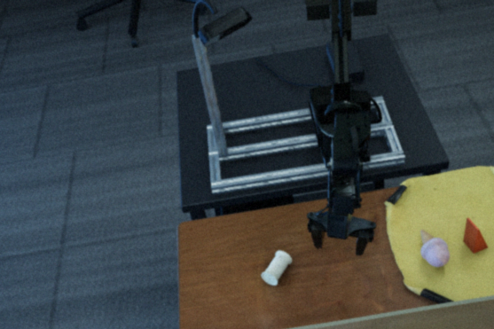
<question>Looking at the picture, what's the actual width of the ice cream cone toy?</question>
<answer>3.9cm</answer>
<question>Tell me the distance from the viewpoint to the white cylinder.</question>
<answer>100.3cm</answer>
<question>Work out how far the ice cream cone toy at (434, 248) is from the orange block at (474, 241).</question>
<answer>6.8cm</answer>
